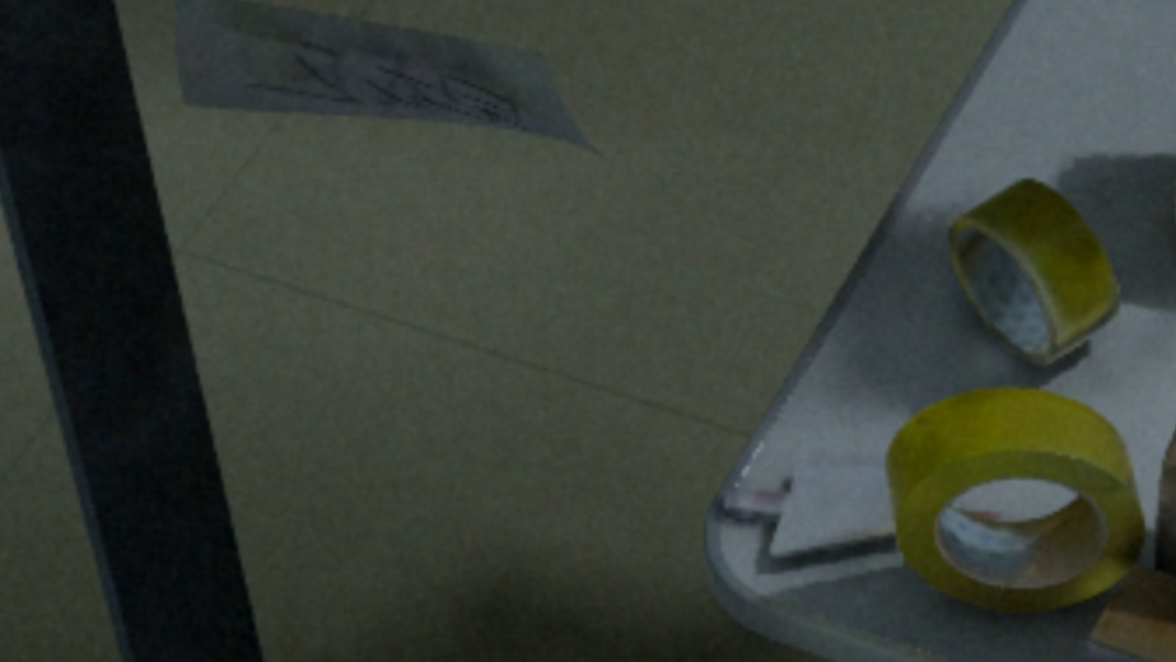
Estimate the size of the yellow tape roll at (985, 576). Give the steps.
Actual size ~ 13.2 cm
Edge pixels: (889, 500), (1141, 500)
Size in pixels = 1141 - 889 = 252 px
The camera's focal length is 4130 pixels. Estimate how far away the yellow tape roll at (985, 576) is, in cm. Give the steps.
Depth = focal length * actual size / size in pixels = 4130 * 13.2 / 252 = 216.3 cm
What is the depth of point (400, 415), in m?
3.35
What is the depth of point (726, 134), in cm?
355.5
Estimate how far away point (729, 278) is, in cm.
343.1
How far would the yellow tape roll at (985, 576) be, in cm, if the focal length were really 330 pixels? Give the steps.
Depth = focal length * actual size / size in pixels = 330 * 13.2 / 252 = 17.3 cm
